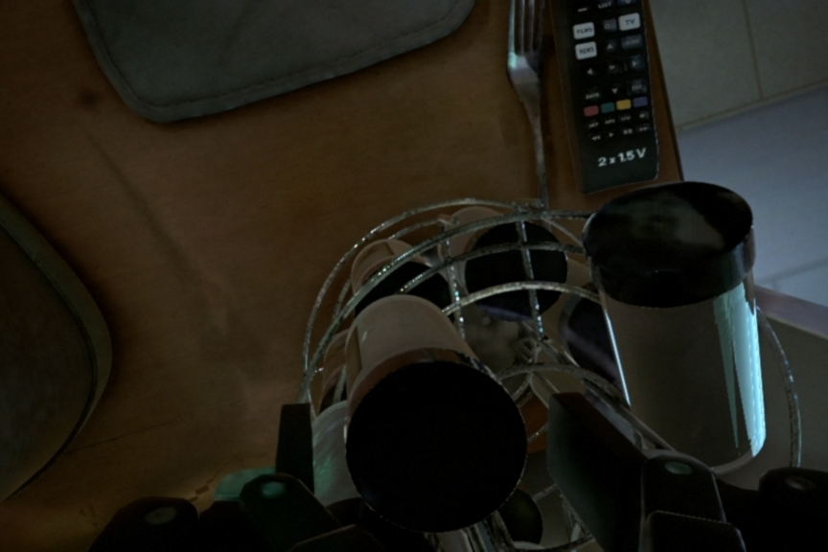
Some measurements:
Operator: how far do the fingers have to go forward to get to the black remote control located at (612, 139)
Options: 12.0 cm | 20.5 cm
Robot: 20.5 cm
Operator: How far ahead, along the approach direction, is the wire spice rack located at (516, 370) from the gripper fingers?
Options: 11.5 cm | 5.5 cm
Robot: 5.5 cm
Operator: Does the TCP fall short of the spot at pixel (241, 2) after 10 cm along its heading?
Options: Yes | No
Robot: Yes
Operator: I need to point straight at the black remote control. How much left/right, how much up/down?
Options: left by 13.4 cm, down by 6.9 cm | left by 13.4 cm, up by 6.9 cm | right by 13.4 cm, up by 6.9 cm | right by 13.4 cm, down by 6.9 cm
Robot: right by 13.4 cm, up by 6.9 cm
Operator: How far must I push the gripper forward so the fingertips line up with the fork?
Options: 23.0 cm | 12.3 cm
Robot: 23.0 cm
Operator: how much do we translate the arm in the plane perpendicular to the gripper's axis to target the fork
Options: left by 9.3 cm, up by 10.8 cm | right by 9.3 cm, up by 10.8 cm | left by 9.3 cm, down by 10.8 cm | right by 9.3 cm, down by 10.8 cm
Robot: right by 9.3 cm, up by 10.8 cm
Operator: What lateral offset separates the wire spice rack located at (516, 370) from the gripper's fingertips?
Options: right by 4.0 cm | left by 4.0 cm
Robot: right by 4.0 cm
